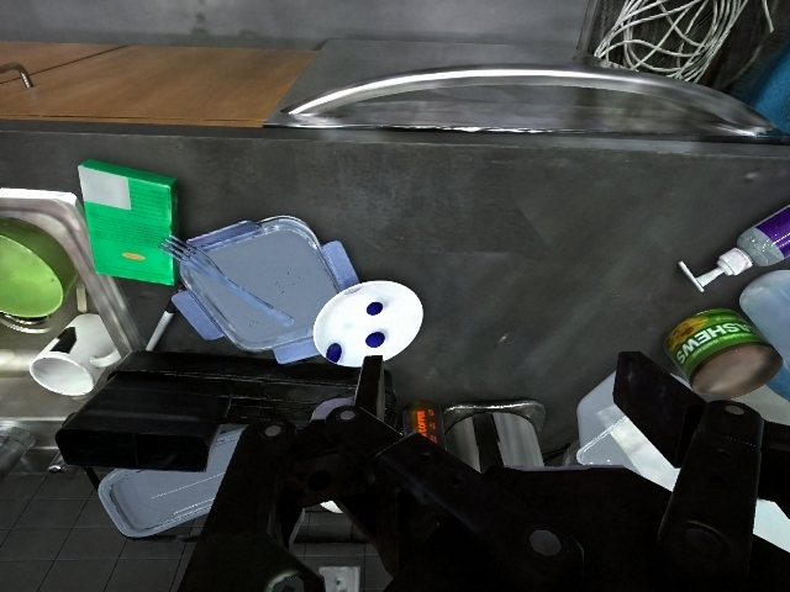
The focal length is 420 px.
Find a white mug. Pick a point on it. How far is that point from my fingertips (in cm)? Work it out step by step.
Where the fingertips would meet: pixel (491, 359), depth ≈ 16.9 cm
White mug: pixel (78, 339), depth ≈ 65.3 cm
Forward = object depth − fingertip depth = 65.3 − 16.9 = 48.4 cm
Right of the fingertips ≈ -52.9 cm
Down from the fingertips ≈ 4.2 cm
Distance = √(forward² + right² + down²) = √(48.4² + (-52.9)² + 4.2²) = 71.8 cm
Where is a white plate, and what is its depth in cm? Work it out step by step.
Position in the image: (372, 332)
Edges: (313, 334), (423, 311)
Apparent size = √((423 − 313)² + (334 − 311)²) = 112 px
Physical size ≈ 13.9 cm
Distance = focal length × physical size / apparent size = 420 × 13.9 / 112 = 52.1 cm
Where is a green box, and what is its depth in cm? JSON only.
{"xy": [117, 248], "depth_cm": 45.6}
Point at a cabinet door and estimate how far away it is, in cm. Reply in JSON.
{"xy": [187, 85], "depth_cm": 68.5}
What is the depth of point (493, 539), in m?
0.069
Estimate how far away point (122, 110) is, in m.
0.563
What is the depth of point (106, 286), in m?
0.511
